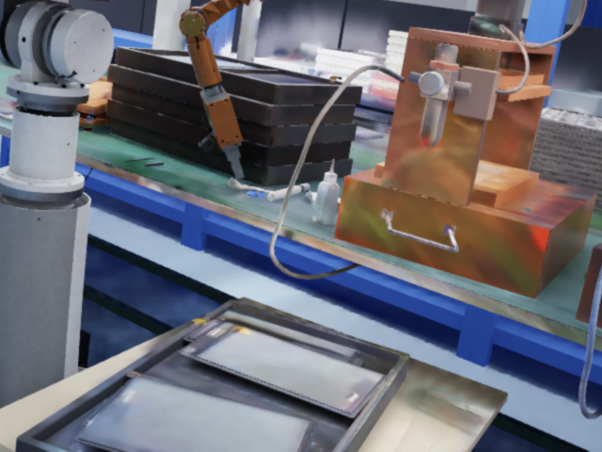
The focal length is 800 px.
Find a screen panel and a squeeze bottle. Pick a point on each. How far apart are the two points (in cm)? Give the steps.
Screen panel: at (261, 358), depth ≈ 117.0 cm
Squeeze bottle: at (321, 213), depth ≈ 136.6 cm
Offset across the image ≈ 22.9 cm
Depth offset = 136.6 - 117.0 = 19.6 cm
Straight-line distance = √(offset across the image² + depth offset²) = √(22.9² + 19.6²) = 30.1 cm
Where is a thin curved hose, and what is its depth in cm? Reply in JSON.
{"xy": [283, 270], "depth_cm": 138.3}
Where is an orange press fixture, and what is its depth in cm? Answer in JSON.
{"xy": [450, 93], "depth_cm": 113.9}
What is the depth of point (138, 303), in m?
2.845
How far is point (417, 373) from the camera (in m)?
1.298
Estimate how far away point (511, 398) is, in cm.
252.6
